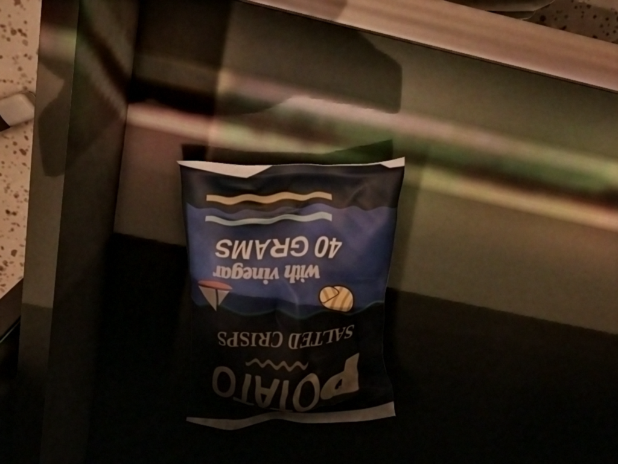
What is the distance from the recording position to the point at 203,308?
0.364 metres

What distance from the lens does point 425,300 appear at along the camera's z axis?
415 millimetres

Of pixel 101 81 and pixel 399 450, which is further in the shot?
pixel 399 450

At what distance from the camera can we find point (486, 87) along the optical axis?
36.4 centimetres

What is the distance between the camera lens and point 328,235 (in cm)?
35.8

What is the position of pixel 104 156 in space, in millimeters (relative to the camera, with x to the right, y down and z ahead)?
(-120, -44, 339)

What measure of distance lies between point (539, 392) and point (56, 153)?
378 millimetres

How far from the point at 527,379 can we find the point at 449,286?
0.102 meters

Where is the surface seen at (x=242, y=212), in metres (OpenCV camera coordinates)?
(-0.040, -0.012, 0.354)

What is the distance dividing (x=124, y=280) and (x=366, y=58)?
0.731ft

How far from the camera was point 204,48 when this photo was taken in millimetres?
354

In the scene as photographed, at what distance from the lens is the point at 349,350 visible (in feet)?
1.258

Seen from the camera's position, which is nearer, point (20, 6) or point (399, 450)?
point (399, 450)

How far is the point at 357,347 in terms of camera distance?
388mm

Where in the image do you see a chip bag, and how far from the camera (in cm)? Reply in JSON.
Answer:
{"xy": [266, 287], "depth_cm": 35.9}

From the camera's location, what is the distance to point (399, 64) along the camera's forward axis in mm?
359

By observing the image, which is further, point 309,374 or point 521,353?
point 521,353

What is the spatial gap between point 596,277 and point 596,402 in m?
0.108
